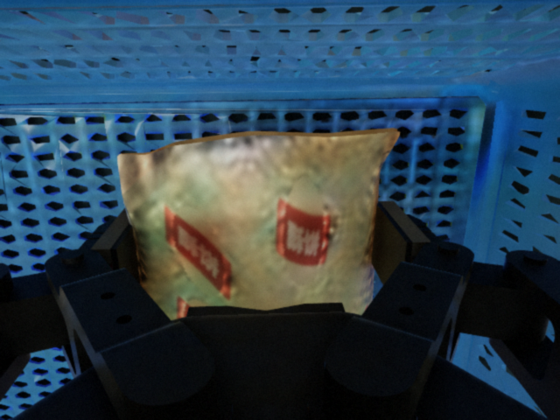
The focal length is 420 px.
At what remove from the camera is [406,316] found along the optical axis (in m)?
0.070

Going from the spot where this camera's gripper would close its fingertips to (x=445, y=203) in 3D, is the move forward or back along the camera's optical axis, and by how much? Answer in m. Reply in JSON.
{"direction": "forward", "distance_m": 0.049}

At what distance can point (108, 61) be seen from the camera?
0.142 m

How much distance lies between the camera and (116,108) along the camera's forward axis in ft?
0.582

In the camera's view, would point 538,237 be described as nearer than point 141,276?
No

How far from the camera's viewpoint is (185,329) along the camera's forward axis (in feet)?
0.205

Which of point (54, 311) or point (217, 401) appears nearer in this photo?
point (217, 401)

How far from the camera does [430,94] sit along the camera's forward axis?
0.183 meters

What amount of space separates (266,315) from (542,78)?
14.5cm

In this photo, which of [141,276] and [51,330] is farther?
[141,276]

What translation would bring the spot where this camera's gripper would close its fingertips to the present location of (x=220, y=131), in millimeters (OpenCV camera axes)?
(-20, -40, 33)

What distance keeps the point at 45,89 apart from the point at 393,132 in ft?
0.453

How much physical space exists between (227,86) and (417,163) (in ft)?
0.307

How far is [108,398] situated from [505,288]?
86 mm

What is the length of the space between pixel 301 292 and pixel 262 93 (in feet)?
0.298

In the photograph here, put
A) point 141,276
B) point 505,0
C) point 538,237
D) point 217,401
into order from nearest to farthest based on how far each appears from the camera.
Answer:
point 217,401 → point 505,0 → point 141,276 → point 538,237

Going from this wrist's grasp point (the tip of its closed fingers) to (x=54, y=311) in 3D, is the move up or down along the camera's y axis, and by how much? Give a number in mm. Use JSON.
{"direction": "down", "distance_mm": 17}

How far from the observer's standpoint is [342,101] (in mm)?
182

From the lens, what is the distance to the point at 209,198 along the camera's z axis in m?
0.112

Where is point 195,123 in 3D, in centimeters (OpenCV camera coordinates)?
(-3.6, -3.7, 18.1)

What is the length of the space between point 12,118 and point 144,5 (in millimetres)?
132

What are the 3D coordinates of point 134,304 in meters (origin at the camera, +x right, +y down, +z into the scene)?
(-0.025, 0.016, 0.073)

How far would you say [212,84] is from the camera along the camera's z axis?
0.567 ft

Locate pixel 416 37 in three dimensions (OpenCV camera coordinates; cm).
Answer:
(3.6, -4.6, 11.3)

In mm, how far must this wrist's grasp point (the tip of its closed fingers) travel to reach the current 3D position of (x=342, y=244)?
33

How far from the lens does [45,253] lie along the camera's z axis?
0.197 metres

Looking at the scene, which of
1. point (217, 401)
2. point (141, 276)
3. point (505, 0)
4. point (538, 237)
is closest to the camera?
point (217, 401)
